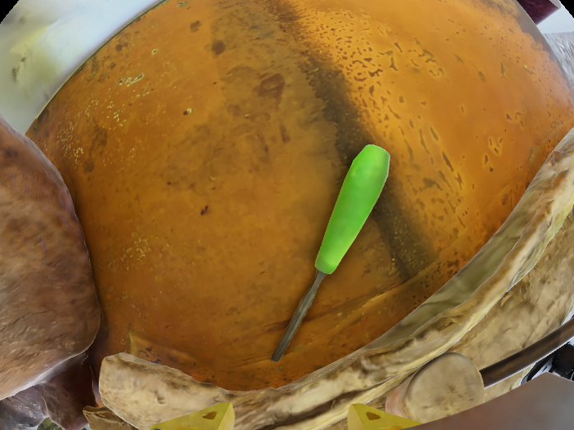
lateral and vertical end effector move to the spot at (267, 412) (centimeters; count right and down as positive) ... (-1.8, +8.3)
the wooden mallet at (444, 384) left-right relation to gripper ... right
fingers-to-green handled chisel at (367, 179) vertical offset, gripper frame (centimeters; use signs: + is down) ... -8.5
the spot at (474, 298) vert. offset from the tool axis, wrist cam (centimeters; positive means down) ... -2.1
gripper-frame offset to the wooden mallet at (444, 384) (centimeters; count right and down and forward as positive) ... (+10.1, +2.5, +1.9)
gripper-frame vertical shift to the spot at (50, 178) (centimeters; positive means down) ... -10.8
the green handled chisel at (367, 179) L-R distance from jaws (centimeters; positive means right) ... +6.5
